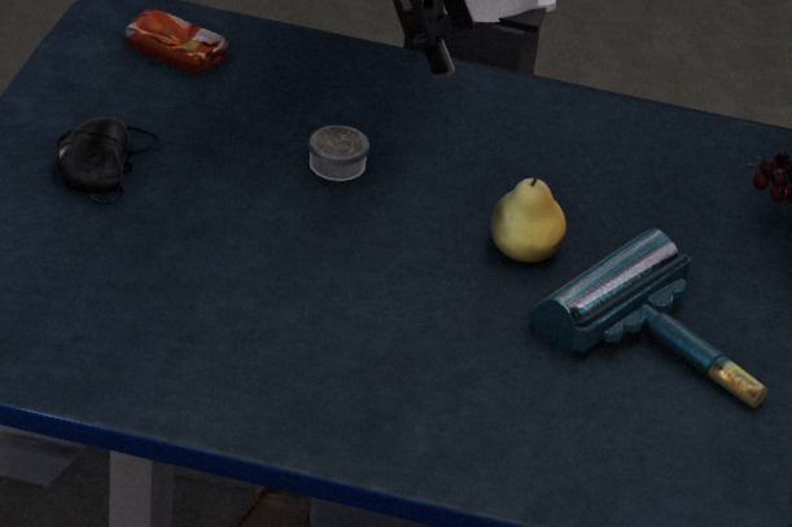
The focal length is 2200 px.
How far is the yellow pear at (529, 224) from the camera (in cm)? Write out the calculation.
Real span ≈ 7.5 cm
Opposite edges: (503, 197), (555, 250)
Apparent span = √((555 − 503)² + (250 − 197)²) = 74 px
Distance from the camera = focal length × real span ÷ apparent span = 2200 × 7.5 ÷ 74 = 223.0 cm
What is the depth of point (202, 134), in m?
2.329
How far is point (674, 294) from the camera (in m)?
2.154
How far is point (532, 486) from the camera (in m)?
1.953
